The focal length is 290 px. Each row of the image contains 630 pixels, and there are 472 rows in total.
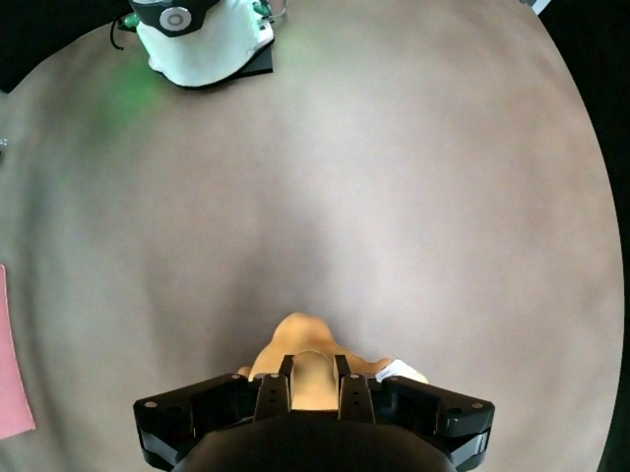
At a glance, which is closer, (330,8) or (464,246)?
(464,246)

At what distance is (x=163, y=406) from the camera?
83 mm

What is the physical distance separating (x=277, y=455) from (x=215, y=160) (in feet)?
1.135

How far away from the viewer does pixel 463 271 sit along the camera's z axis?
0.319 meters

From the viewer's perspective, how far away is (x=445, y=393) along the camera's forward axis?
9.9 cm

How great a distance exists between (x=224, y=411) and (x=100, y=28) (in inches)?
27.21

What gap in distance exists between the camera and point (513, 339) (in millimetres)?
308

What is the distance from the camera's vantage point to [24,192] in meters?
0.335

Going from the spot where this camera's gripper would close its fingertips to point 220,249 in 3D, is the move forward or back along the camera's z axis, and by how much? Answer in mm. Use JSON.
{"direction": "forward", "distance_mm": 151}

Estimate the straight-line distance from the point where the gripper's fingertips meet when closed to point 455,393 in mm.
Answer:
97

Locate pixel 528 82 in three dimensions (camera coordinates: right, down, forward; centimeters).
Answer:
(35.8, -25.9, 35.4)

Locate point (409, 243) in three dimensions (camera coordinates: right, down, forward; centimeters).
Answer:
(10.7, 0.8, 32.3)

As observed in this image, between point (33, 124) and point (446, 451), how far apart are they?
2.322 feet

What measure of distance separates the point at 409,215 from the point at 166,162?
12.09 inches

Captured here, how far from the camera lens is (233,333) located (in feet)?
1.023

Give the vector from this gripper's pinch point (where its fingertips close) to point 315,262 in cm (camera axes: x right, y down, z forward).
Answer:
(0.1, -5.7, 14.9)

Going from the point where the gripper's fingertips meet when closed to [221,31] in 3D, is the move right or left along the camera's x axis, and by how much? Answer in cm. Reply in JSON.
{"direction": "left", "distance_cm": 10.7}

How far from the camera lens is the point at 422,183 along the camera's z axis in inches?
13.06

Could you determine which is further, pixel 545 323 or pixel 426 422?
pixel 545 323

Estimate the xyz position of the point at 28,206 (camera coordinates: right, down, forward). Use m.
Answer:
(-0.495, -0.052, 0.332)

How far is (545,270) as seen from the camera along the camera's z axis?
31.8cm

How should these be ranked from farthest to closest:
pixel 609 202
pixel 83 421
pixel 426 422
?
pixel 609 202, pixel 83 421, pixel 426 422

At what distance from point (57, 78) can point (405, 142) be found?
65.6cm

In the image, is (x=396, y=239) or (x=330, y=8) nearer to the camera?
(x=396, y=239)

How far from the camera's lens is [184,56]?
0.280 meters

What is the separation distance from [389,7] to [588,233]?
48.7 centimetres

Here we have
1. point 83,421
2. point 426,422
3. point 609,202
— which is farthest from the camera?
point 609,202
